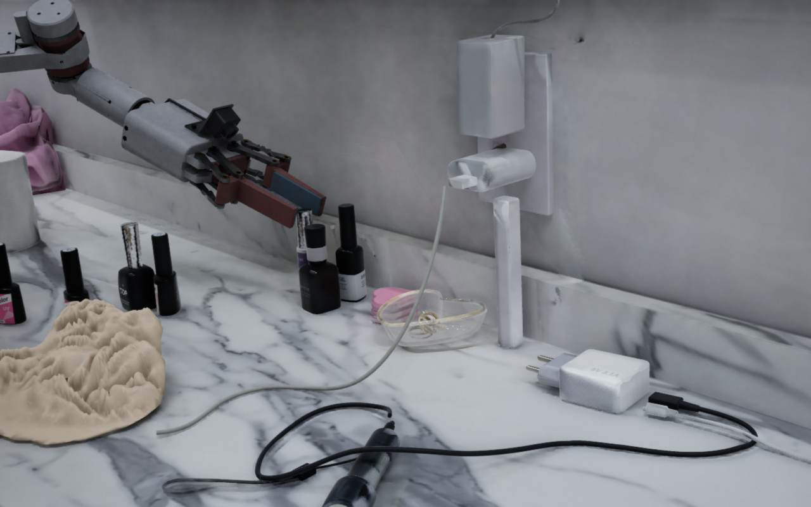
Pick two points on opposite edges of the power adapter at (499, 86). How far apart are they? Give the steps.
Physical span ≈ 5.3 cm
Edge pixels: (457, 86), (524, 86)
Span in pixels = 524 - 457 = 67 px
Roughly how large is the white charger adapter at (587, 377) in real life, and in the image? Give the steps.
Physical span ≈ 8.0 cm
Edge pixels: (539, 367), (648, 390)
Span in pixels = sqrt((648 - 539)^2 + (390 - 367)^2) = 111 px
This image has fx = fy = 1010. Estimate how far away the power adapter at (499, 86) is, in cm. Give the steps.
Distance = focal length * physical span / span in pixels = 1010 * 5.3 / 67 = 79.9 cm
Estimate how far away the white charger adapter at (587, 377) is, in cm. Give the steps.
Distance = focal length * physical span / span in pixels = 1010 * 8.0 / 111 = 72.8 cm
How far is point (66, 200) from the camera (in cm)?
141.5
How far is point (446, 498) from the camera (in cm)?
61.5
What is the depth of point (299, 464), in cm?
66.5
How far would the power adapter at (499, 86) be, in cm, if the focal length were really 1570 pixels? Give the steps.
Distance = focal length * physical span / span in pixels = 1570 * 5.3 / 67 = 124.2 cm
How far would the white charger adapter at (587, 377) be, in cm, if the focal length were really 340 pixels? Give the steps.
Distance = focal length * physical span / span in pixels = 340 * 8.0 / 111 = 24.5 cm
